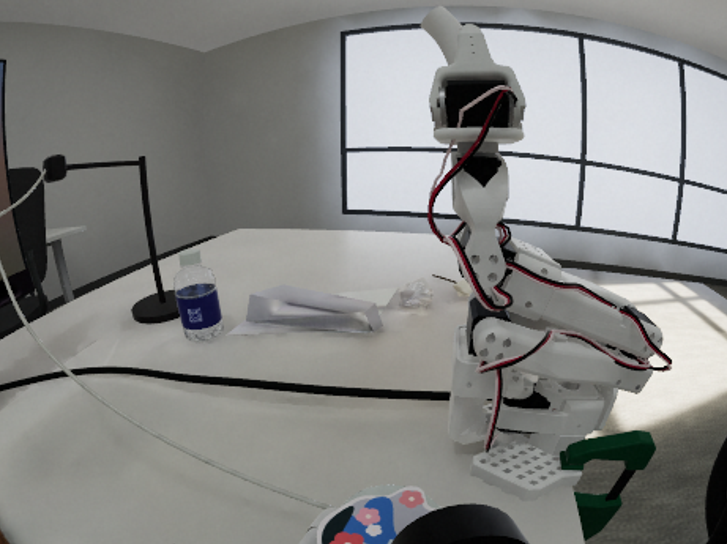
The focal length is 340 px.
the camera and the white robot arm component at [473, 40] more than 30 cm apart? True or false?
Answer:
False.
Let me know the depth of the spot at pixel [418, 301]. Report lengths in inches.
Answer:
19.9 in.
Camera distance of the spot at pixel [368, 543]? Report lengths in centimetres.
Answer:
6.3 cm.
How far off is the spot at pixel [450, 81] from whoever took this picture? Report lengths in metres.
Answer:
0.145 m.
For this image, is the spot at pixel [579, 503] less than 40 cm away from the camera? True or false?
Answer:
True.
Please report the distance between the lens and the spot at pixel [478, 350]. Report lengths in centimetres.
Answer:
17.9 cm.
